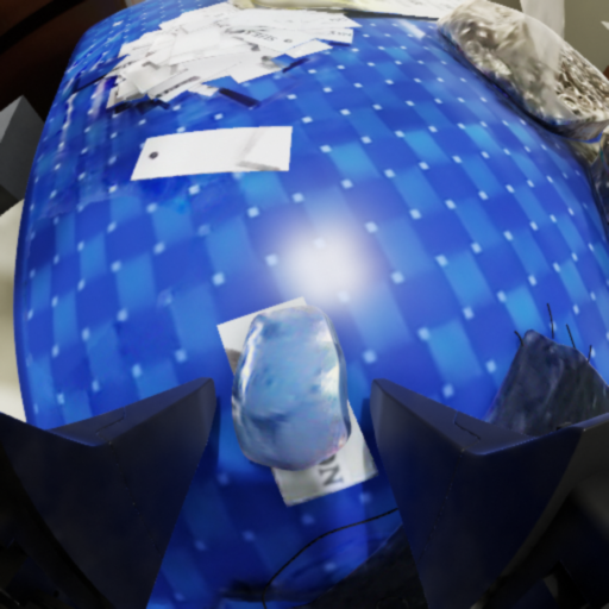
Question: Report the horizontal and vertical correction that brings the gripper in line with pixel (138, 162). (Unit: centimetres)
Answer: Left: 8.2 cm, up: 9.3 cm.

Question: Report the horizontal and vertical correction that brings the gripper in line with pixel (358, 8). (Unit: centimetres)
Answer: Right: 5.2 cm, up: 26.9 cm.

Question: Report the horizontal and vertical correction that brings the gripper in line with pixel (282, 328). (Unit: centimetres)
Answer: Left: 0.3 cm, up: 2.0 cm.

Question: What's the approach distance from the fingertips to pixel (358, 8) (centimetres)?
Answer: 14.5 cm.

